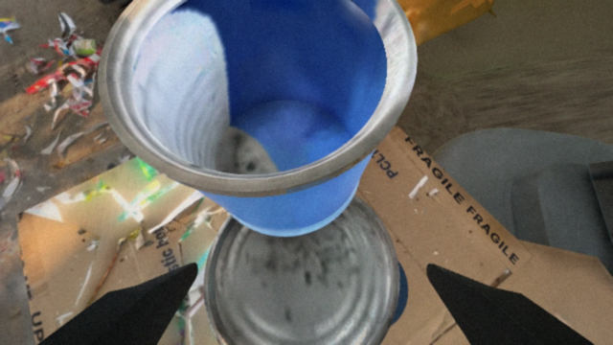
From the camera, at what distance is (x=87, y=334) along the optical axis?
58mm

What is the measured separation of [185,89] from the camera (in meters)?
0.083

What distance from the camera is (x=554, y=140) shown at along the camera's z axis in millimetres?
558

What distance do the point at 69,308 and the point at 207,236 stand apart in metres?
0.165

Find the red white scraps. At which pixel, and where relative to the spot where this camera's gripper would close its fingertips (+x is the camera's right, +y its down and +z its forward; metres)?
(73,58), offset (-1.017, -0.536, 0.936)

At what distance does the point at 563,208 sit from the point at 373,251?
0.517m

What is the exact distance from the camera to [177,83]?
0.078 metres

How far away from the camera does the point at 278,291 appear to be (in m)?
0.095

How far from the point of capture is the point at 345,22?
0.073m

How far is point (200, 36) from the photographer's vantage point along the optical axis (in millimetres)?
78

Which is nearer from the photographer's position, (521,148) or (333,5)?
(333,5)

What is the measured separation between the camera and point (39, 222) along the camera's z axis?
0.317 meters

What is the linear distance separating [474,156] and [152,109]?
25.16 inches

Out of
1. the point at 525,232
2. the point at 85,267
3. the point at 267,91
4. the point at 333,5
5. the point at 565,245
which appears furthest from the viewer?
the point at 525,232

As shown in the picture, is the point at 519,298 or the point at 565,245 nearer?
the point at 519,298

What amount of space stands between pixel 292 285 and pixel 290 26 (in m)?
0.095

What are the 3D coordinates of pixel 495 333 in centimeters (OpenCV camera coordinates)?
(5.4, 4.6, 6.9)

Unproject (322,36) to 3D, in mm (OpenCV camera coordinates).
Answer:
(5, -46, 83)
